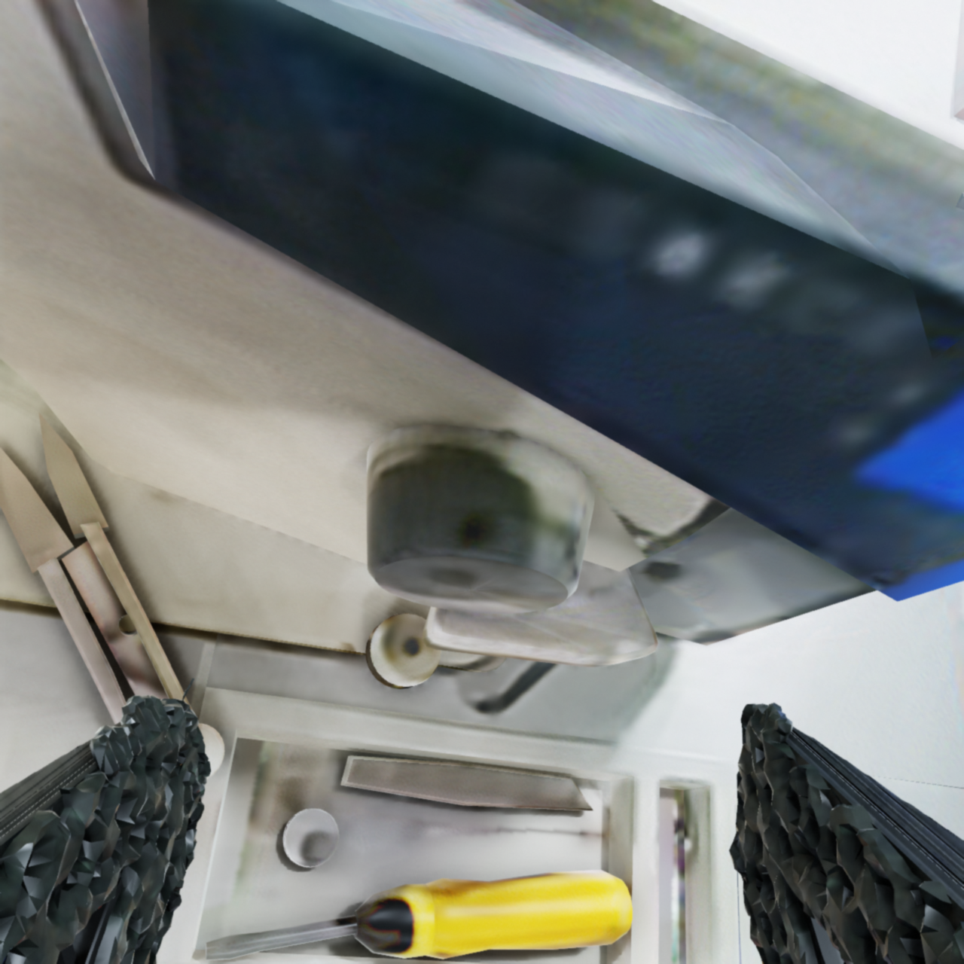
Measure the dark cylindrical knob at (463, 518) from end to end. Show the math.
Physical size ≈ 5.0 cm
Edge pixels: (366, 507), (588, 534)
Apparent size = sqrt((588 - 366)^2 + (534 - 507)^2) = 224 px
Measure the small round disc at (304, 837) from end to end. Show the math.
Physical size ≈ 1.7 cm
Edge pixels: (283, 837), (338, 837)
Apparent size = 338 - 283 = 55 px
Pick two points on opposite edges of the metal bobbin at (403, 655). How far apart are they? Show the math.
Physical size ≈ 2.3 cm
Edge pixels: (385, 619), (417, 684)
Apparent size = sqrt((417 - 385)^2 + (684 - 619)^2) = 72 px
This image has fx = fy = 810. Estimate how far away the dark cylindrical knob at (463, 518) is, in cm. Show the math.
Distance from the camera = focal length * physical size / apparent size = 810 * 5.0 / 224 = 18.1 cm
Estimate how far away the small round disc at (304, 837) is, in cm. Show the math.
Distance from the camera = focal length * physical size / apparent size = 810 * 1.7 / 55 = 25.0 cm
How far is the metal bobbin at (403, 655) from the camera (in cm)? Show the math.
Distance from the camera = focal length * physical size / apparent size = 810 * 2.3 / 72 = 25.9 cm
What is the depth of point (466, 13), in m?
0.097
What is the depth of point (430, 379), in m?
0.156
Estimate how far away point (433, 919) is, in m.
0.241
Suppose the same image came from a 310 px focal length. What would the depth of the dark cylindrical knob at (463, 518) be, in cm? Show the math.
Distance from the camera = focal length * physical size / apparent size = 310 * 5.0 / 224 = 6.9 cm
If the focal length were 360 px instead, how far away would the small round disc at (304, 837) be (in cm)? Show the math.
Distance from the camera = focal length * physical size / apparent size = 360 * 1.7 / 55 = 11.1 cm
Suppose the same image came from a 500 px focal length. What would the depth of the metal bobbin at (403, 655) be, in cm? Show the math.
Distance from the camera = focal length * physical size / apparent size = 500 * 2.3 / 72 = 16.0 cm
